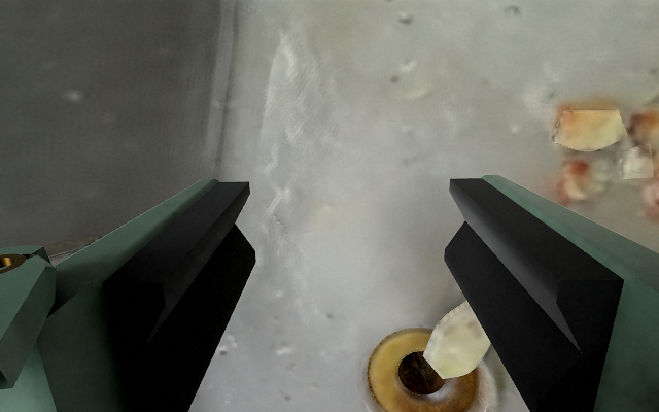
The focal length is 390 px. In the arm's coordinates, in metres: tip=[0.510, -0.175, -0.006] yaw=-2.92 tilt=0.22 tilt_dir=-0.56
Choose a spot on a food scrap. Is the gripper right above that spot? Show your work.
Food scrap: at (587, 126)
Going straight down, the gripper lands at: (375, 182)
Error right in the picture ≈ 0.086 m
Error up in the picture ≈ 0.024 m
Picture right, in the arm's axes = (cos(yaw), sin(yaw)) = (cos(-2.92), sin(-2.92)) = (-0.976, -0.220)
Picture up, in the arm's axes = (-sin(yaw), cos(yaw)) = (0.220, -0.976)
Move = error right * picture right + error up * picture up = 0.086 * (-0.976, -0.220) + 0.024 * (0.220, -0.976) = (-0.079, -0.042) m
Target = tip + move = (0.510, -0.175) + (-0.079, -0.042) = (0.431, -0.217) m
Distance to move = sqrt((-0.079)^2 + (-0.042)^2) = 0.089 m
Lined up (within 0.02 m)? 0.089 >= 0.02, so no
